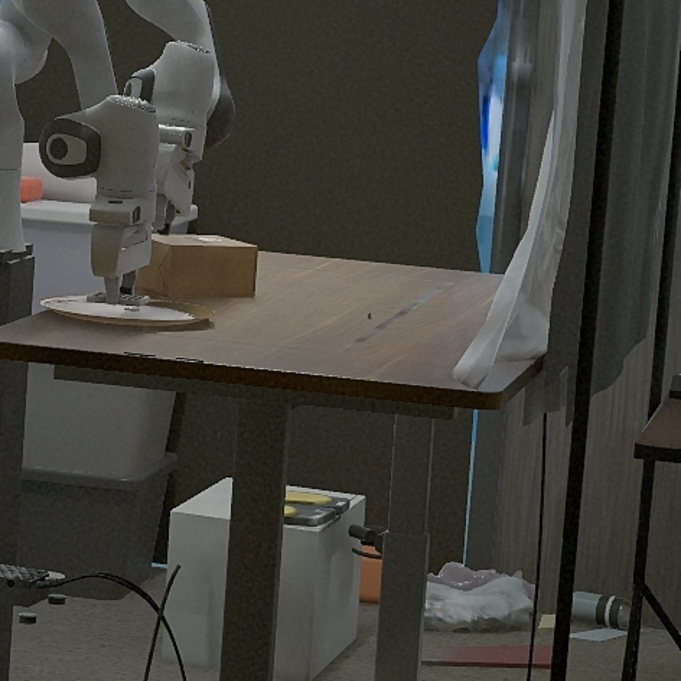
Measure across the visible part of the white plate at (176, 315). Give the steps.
Physical span ~ 25.9 cm
Edges: (40, 305), (211, 316)
Span in the image = sqrt((211 - 40)**2 + (316 - 305)**2) = 171 px
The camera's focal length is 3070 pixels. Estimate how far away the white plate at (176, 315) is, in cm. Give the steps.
Distance = focal length * physical span / span in the image = 3070 * 25.9 / 171 = 465.0 cm
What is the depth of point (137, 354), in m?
4.139
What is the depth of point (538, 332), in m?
4.333
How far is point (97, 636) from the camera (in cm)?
624.1
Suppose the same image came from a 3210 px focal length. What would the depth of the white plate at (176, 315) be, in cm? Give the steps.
Distance = focal length * physical span / span in the image = 3210 * 25.9 / 171 = 486.2 cm
